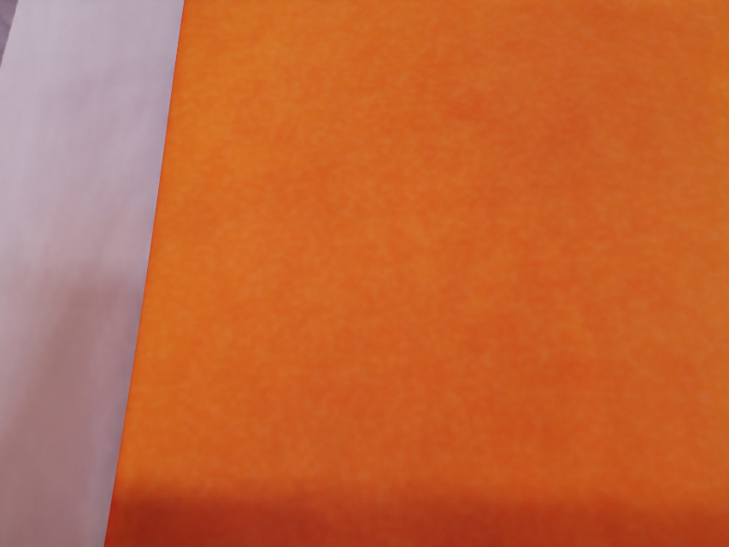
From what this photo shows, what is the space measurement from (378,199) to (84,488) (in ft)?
0.22

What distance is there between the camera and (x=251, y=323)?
98mm

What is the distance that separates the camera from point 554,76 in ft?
0.35

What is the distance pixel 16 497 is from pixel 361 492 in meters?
0.07

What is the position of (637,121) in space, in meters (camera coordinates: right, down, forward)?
(0.032, -0.018, 0.105)

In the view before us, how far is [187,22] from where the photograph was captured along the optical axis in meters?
0.12

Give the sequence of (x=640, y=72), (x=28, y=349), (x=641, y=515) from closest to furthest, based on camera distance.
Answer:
1. (x=641, y=515)
2. (x=640, y=72)
3. (x=28, y=349)

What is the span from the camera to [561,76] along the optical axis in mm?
108

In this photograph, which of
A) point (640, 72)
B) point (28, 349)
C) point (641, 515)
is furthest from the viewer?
point (28, 349)

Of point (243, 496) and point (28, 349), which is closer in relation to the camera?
point (243, 496)

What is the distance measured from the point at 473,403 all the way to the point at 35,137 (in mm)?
104

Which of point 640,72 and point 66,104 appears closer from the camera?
point 640,72

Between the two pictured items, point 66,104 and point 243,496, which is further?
point 66,104

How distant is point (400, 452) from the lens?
0.299 feet

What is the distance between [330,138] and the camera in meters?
0.11

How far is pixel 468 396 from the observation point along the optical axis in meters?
0.09

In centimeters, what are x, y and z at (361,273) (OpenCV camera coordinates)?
(0.0, 0.0, 9.9)

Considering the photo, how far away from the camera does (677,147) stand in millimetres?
103

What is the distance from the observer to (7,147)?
161mm

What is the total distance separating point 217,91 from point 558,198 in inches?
1.68

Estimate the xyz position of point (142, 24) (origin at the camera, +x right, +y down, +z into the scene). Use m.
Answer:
(-0.041, -0.046, 0.169)

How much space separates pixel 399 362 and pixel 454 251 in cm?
1.4
